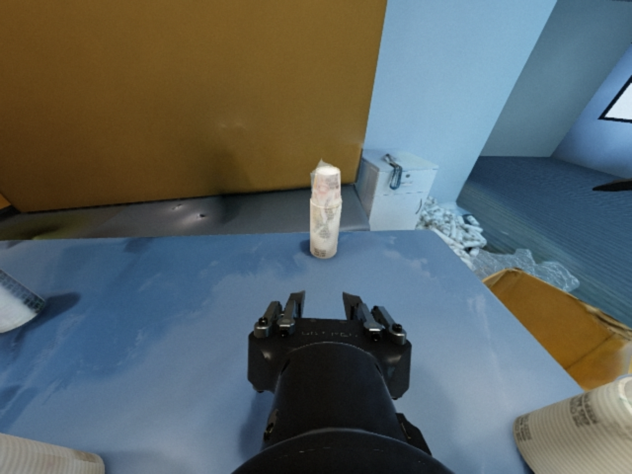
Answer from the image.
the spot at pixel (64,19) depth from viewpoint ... 27.9 in.
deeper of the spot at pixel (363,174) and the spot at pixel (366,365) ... The spot at pixel (363,174).
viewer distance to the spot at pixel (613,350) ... 32.1 in.
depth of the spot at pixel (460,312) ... 12.3 in.
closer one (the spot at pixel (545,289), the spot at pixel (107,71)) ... The spot at pixel (107,71).
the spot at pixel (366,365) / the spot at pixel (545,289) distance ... 58.6 in.
